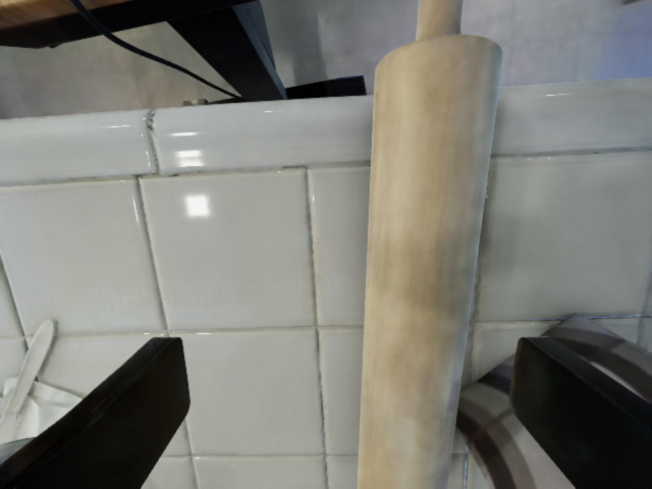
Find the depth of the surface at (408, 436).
Roughly 144 mm.
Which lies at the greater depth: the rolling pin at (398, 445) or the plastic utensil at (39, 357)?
The plastic utensil.
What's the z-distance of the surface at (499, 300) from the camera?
Roughly 186 mm.
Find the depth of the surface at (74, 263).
Roughly 192 mm.
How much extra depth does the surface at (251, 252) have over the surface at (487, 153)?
Roughly 64 mm.
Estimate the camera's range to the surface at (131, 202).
Roughly 181 mm.
